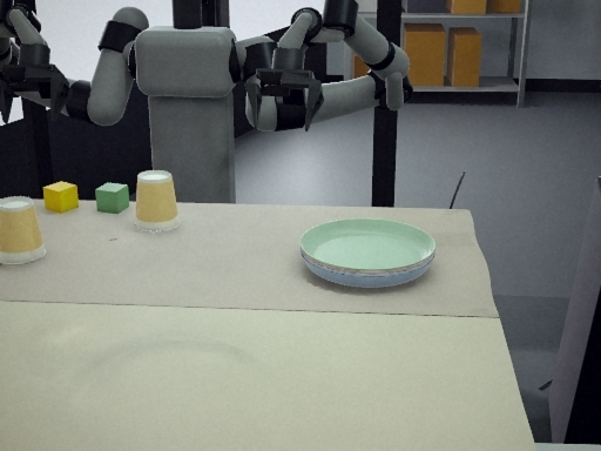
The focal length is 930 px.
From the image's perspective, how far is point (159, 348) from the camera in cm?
109.4

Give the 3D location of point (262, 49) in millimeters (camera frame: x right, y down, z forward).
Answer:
(-77, -355, 1886)

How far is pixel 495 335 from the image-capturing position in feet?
3.69

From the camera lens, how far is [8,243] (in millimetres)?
1312

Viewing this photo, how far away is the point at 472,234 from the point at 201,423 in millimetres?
633

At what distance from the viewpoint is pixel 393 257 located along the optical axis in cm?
130.5

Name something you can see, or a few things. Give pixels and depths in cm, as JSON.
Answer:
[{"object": "green block", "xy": [106, 197], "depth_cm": 150.9}, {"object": "light blue dish", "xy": [350, 280], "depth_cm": 123.4}, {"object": "light green bowl", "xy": [321, 240], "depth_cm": 136.1}, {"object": "yellow block", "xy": [53, 195], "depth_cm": 151.1}, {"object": "paper cup", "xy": [149, 189], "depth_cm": 141.8}]

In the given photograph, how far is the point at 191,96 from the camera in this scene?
192.0 cm

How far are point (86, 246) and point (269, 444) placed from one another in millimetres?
585

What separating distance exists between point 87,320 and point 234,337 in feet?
0.63

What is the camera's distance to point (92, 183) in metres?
3.70

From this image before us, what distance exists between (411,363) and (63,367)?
15.48 inches

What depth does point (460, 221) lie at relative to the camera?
1.48 m

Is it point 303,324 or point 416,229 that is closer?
point 303,324

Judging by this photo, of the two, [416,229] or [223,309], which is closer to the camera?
[223,309]

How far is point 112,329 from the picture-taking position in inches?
44.83

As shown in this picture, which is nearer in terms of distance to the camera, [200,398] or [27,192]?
[200,398]

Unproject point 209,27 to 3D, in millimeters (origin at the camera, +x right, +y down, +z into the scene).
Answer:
(-187, -407, 1921)
